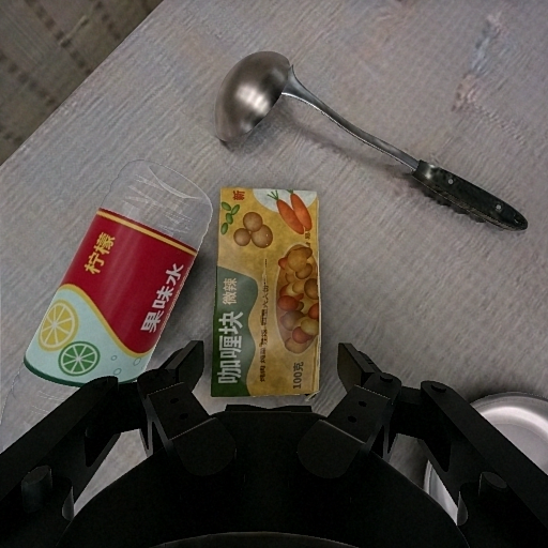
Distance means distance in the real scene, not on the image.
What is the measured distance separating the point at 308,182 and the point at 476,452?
0.18m

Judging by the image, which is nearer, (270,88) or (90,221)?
(270,88)

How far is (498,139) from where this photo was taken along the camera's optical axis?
0.633 feet

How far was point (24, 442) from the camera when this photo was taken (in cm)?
6.2

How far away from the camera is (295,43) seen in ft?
0.66

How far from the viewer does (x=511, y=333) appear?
176 millimetres

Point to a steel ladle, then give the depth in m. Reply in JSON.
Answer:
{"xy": [257, 82], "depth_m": 0.148}

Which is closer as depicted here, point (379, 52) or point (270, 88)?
point (270, 88)

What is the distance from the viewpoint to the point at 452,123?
0.637 ft

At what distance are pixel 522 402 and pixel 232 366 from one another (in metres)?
0.21

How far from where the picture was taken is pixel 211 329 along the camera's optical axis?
0.576ft

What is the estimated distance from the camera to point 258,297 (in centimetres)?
15.7

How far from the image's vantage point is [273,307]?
0.512 ft

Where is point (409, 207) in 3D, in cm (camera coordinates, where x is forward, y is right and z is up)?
(18.7, 11.3, 5.6)

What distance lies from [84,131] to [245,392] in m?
0.25

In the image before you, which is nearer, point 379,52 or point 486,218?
point 486,218

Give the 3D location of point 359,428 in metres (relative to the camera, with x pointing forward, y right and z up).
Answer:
(0.063, 0.024, -0.043)

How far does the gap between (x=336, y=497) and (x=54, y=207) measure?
259 mm
